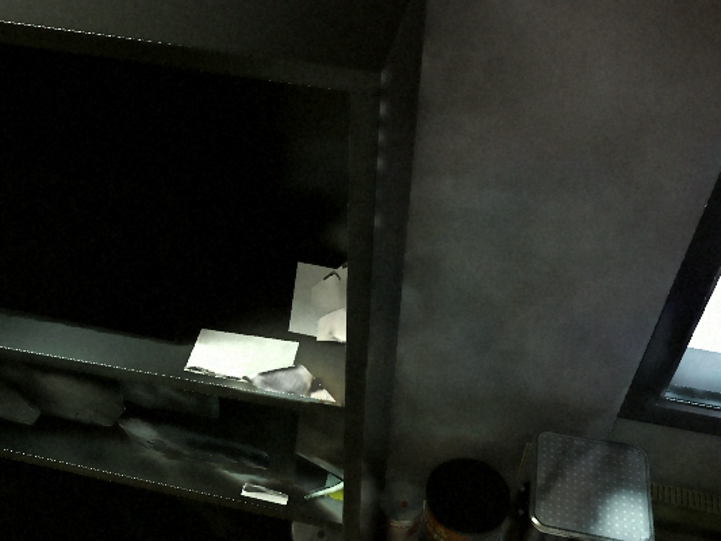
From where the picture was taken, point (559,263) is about 122 centimeters away.
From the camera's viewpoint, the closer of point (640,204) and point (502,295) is point (640,204).
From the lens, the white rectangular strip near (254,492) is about 133 centimeters away.
